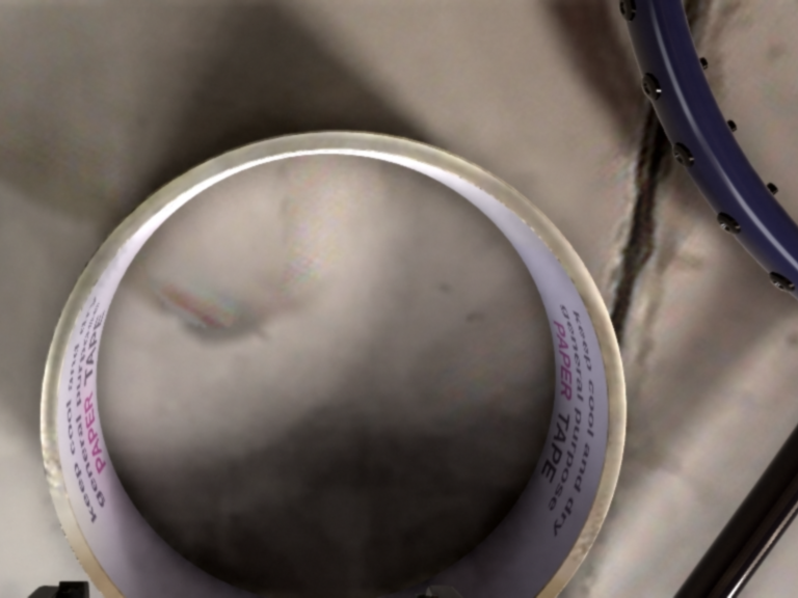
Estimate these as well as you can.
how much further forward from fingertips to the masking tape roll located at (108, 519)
Roughly 0.037 metres
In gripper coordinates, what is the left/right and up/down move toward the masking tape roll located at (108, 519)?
Left 0.023 metres, down 0.015 metres
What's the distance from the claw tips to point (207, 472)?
Roughly 0.054 metres
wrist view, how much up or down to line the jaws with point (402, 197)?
Up 0.029 metres
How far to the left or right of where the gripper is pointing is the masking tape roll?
Left 0.023 metres
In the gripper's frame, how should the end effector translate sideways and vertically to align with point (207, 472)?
Left 0.009 metres, down 0.016 metres
